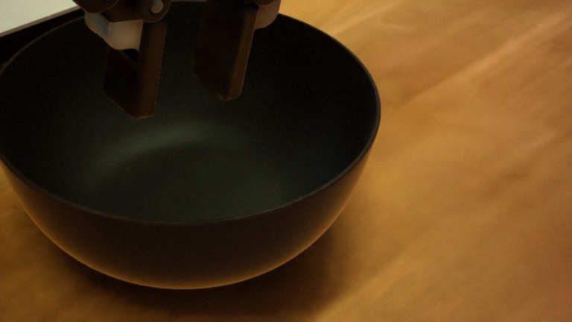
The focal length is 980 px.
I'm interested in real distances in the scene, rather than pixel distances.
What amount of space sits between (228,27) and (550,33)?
33.5 cm

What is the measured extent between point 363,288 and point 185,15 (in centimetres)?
16.8

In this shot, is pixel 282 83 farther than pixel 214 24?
Yes

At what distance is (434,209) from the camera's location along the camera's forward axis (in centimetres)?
47.8

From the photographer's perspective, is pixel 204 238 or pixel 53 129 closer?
pixel 204 238

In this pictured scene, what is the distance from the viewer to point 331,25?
61.2 cm

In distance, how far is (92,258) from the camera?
0.392 metres

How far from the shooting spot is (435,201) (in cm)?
48.2

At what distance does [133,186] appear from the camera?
476 mm

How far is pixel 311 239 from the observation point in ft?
1.343

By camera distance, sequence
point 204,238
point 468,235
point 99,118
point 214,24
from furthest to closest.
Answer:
1. point 99,118
2. point 468,235
3. point 204,238
4. point 214,24

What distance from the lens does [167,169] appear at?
1.600 ft

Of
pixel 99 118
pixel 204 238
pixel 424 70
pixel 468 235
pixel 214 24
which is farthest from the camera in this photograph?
pixel 424 70

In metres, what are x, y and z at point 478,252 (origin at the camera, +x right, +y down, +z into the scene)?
(0.089, 0.042, 0.455)

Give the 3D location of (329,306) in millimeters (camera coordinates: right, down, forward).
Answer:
(19, 63, 424)

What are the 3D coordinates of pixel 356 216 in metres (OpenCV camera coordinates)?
(0.034, 0.027, 0.471)

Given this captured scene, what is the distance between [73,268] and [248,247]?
9.7 cm

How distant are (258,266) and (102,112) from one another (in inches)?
5.63

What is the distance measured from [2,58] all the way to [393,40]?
0.238m

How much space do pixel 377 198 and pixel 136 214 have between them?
0.385ft

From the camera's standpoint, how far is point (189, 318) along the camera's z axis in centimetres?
41.5

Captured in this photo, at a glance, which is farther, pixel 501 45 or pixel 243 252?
pixel 501 45

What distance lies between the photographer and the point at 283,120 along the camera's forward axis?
1.636 feet
